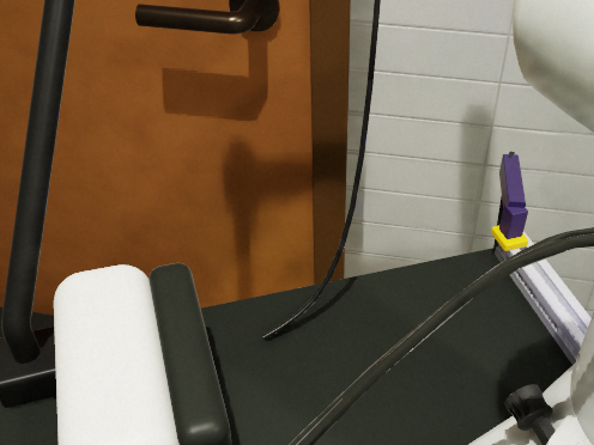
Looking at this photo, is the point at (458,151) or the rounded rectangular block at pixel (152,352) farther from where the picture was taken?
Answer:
The point at (458,151)
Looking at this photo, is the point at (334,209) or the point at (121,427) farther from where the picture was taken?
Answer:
The point at (334,209)
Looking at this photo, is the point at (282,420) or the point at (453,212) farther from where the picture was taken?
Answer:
The point at (453,212)
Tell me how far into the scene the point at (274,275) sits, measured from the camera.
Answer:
119.4 centimetres
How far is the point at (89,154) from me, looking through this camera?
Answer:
111.5 centimetres
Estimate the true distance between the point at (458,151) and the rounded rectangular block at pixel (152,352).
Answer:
76.7 centimetres
